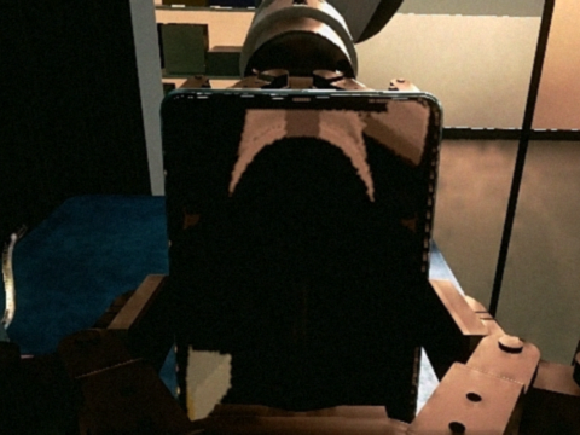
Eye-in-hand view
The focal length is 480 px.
1. Camera distance of the spot at pixel (282, 183)? [inches]
The camera is 5.2 inches from the spot at pixel (282, 183).
2. Camera distance of the spot at pixel (336, 236)? [inches]
The camera is 5.4 inches from the spot at pixel (336, 236).
3. Camera distance of the spot at pixel (112, 264)? [inches]
The camera is 26.2 inches from the spot at pixel (112, 264).
4. Camera distance of the spot at pixel (354, 254)? [inches]
The camera is 5.4 inches from the spot at pixel (354, 254).
5. Camera distance of the spot at pixel (299, 221)? [inches]
The camera is 5.4 inches from the spot at pixel (299, 221).
6. Camera distance of the spot at pixel (226, 162)? [inches]
The camera is 5.2 inches from the spot at pixel (226, 162).
